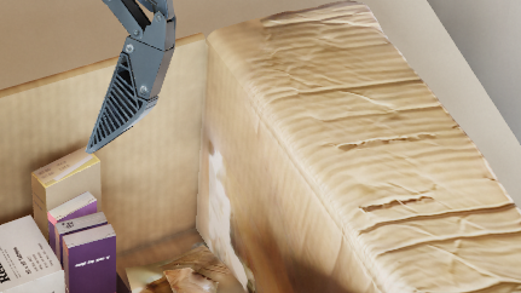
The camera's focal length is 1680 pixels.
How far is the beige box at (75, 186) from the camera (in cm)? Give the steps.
Actual size ≈ 6.2 cm
Edge pixels: (34, 212), (100, 171)
Apparent size = sqrt((100 - 34)^2 + (212 - 171)^2) = 78 px
Depth = focal length * actual size / apparent size = 1680 * 6.2 / 78 = 133.5 cm
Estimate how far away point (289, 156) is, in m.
1.245
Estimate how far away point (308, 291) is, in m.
1.277
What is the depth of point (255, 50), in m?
1.308
